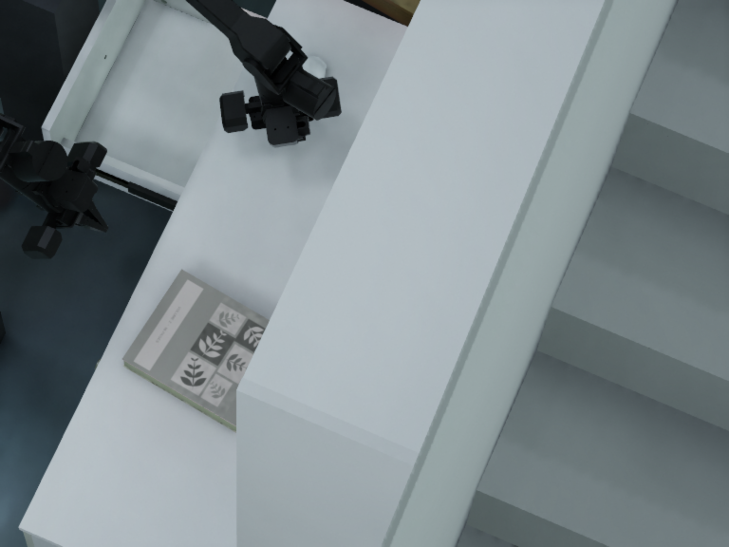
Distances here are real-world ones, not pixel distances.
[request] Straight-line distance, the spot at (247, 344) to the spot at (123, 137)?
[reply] 0.54 metres
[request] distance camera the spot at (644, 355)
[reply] 3.38 metres
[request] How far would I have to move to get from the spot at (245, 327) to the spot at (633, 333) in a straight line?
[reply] 1.06 metres
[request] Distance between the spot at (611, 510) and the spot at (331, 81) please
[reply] 1.13 metres
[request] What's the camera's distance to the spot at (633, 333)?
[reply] 3.35 metres
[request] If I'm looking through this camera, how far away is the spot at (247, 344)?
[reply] 4.27 metres
